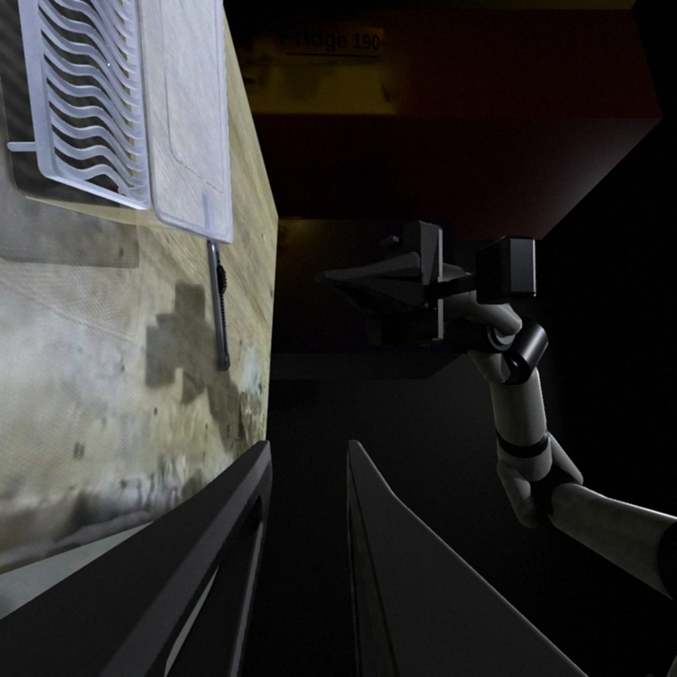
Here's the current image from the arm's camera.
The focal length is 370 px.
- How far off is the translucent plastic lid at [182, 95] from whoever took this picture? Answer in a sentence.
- In this image, the depth of the translucent plastic lid at [182, 95] is roughly 6.9 inches.
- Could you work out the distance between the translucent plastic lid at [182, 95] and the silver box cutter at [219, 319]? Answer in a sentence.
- A string stretched from the translucent plastic lid at [182, 95] to the silver box cutter at [219, 319] would measure 10.9 inches.
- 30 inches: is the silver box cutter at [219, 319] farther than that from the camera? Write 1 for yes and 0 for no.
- 0
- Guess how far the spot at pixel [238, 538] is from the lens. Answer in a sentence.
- The photo places the spot at pixel [238, 538] at a depth of 3.5 inches.
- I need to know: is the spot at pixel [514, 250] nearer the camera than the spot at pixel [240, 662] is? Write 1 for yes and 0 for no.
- 0
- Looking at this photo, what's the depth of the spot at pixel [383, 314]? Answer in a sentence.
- Relative to the camera, the spot at pixel [383, 314] sits at a depth of 13.1 inches.
